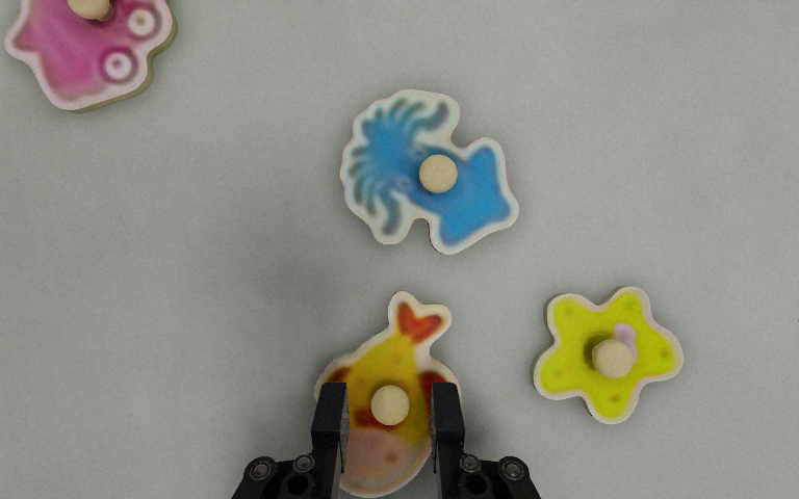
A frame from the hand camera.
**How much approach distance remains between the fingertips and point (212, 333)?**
~3.0 centimetres

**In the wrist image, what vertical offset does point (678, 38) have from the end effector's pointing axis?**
9.4 centimetres up

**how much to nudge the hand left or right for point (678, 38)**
10.2 centimetres to the right

